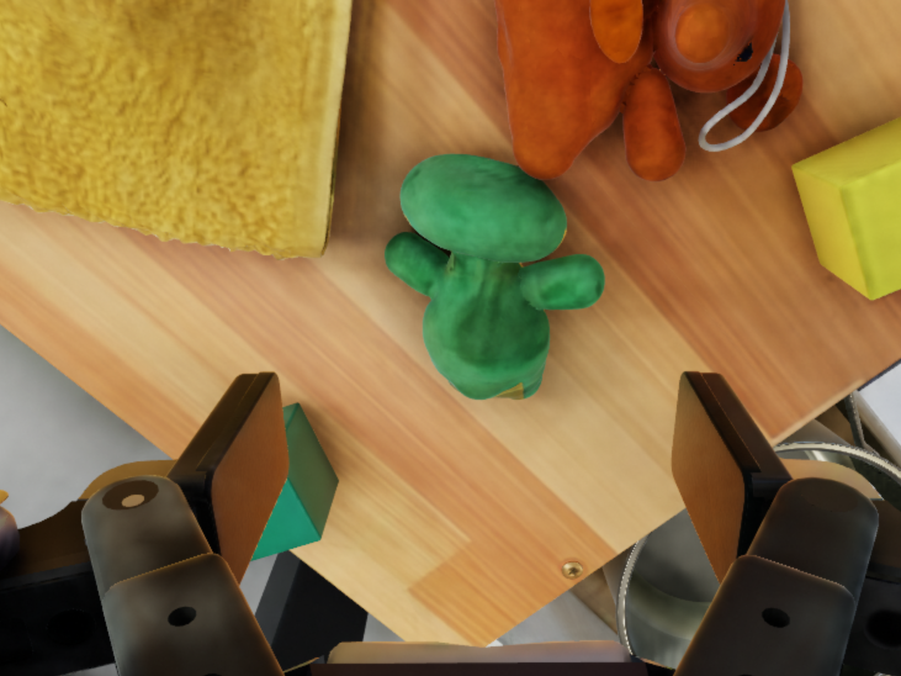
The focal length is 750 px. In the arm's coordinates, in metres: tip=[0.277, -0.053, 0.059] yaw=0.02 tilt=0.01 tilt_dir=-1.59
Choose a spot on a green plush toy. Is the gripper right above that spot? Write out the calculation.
Green plush toy: pixel (448, 202)
Going straight down, the gripper lands at: (478, 339)
Offset right in the image ≈ -0.006 m
Offset up in the image ≈ 0.032 m
Image right, in the arm's axes = (cos(yaw), sin(yaw)) = (cos(0.02), sin(0.02)) = (1.000, 0.020)
Image up, in the arm's axes = (-sin(yaw), cos(yaw)) = (-0.020, 1.000)
Move = offset right × image right + offset up × image up = -0.006 × (1.000, 0.020) + 0.032 × (-0.020, 1.000) = (-0.007, 0.032) m
Goal = tip + move = (0.277, -0.053) + (-0.007, 0.032) = (0.270, -0.021) m
Distance to move = √((-0.007)² + 0.032²) = 0.033 m
Lined up (within 0.02 m)? 0.033 ≥ 0.02, so no
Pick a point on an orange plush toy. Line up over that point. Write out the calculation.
Orange plush toy: pixel (579, 69)
Going straight down, the gripper lands at: (478, 339)
Offset right in the image ≈ 0.021 m
Offset up in the image ≈ 0.061 m
Image right, in the arm's axes = (cos(yaw), sin(yaw)) = (cos(0.02), sin(0.02)) = (1.000, 0.020)
Image up, in the arm's axes = (-sin(yaw), cos(yaw)) = (-0.020, 1.000)
Move = offset right × image right + offset up × image up = 0.021 × (1.000, 0.020) + 0.061 × (-0.020, 1.000) = (0.020, 0.061) m
Goal = tip + move = (0.277, -0.053) + (0.020, 0.061) = (0.297, 0.008) m
Distance to move = √(0.020² + 0.061²) = 0.064 m
Lined up before moving (within 0.02 m)? 0.064 ≥ 0.02, so no
